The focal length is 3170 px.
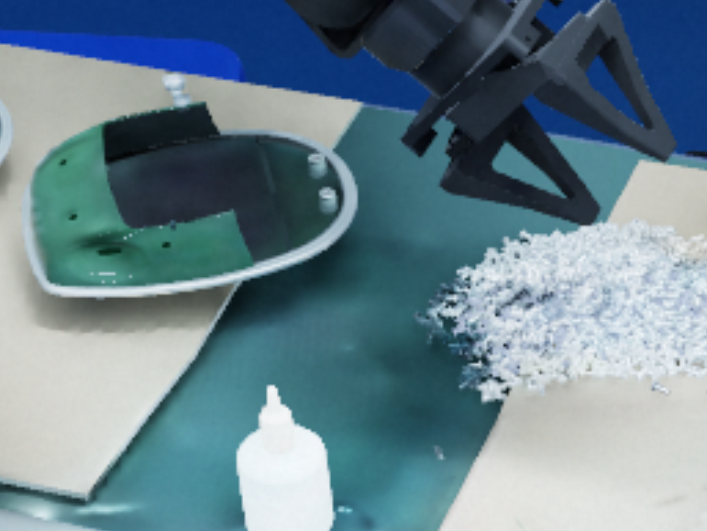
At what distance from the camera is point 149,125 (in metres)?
1.84

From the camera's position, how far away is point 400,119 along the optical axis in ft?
6.31

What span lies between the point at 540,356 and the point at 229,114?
1.003ft

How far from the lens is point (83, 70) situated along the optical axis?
6.498ft

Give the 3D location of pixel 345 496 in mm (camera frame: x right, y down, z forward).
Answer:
(-4, 121, 1658)

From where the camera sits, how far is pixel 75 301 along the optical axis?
1.80 meters

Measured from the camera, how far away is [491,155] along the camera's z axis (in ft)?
5.16

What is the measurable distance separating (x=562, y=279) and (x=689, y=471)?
163 millimetres

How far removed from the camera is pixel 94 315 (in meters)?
1.78

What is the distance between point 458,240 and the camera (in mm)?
1823

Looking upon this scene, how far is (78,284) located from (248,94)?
0.24 metres

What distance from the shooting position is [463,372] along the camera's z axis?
1.72 meters

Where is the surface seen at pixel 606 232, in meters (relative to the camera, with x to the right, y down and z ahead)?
(0.144, -0.019, 1.807)
